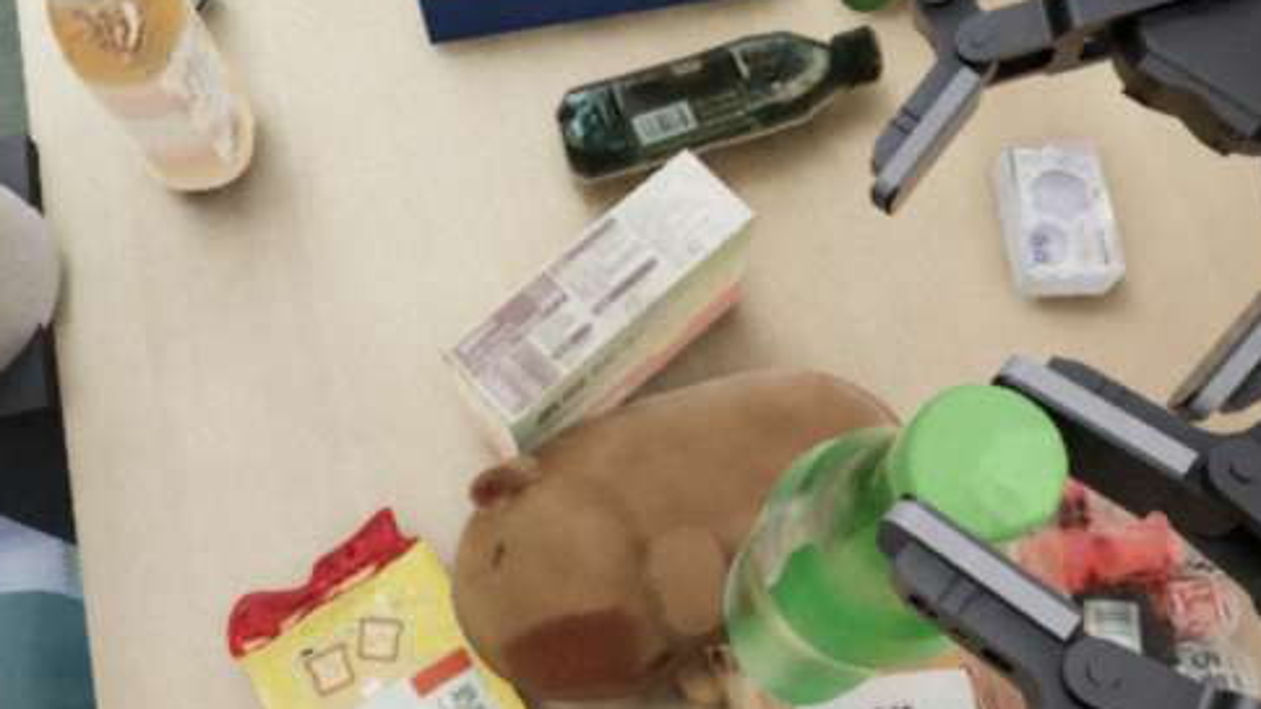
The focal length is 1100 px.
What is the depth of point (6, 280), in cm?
56.8
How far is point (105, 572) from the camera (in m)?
0.564
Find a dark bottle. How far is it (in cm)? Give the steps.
Position in the image: (764, 76)
Opposite edges: (557, 142), (846, 58)
Span in pixels = sqrt((846 - 557)**2 + (142 - 58)**2) = 301 px
True span ~ 16.2 cm
Depth = focal length * true span / span in pixels = 1100 * 16.2 / 301 = 59.2 cm
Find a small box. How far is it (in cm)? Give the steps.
Position in the image: (1074, 207)
Opposite edges: (1043, 143), (1073, 294)
Span in pixels = sqrt((1073 - 1043)**2 + (294 - 143)**2) = 154 px
True span ~ 8.3 cm
Depth = focal length * true span / span in pixels = 1100 * 8.3 / 154 = 59.3 cm
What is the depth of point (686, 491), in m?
0.476
